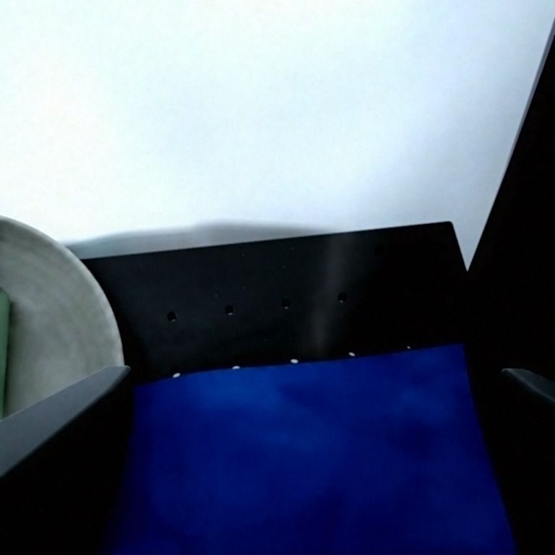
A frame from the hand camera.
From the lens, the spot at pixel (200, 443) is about 27.8 cm away.
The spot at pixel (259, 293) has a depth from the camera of 31.4 cm.
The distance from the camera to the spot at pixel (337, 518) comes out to 26.5 cm.
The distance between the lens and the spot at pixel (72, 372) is 28.8 cm.
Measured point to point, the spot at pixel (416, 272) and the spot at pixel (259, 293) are 8.6 cm apart.
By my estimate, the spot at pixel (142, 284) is 31.5 cm from the camera.
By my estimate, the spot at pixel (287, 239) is 32.9 cm from the camera.
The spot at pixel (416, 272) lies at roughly 32.2 cm from the camera.
